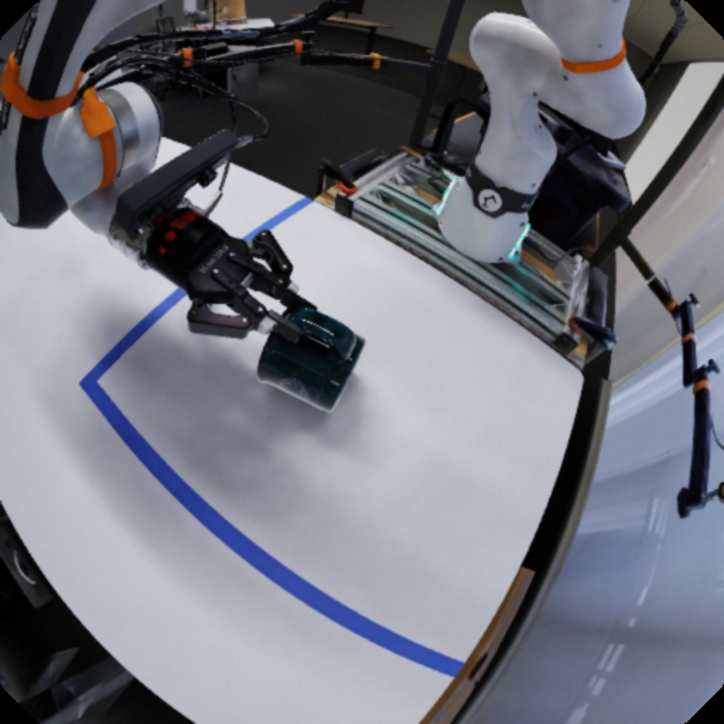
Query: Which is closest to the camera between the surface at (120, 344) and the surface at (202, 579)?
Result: The surface at (202, 579)
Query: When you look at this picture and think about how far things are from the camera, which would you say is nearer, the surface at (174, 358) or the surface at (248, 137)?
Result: The surface at (248, 137)
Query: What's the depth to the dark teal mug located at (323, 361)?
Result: Around 33.5cm
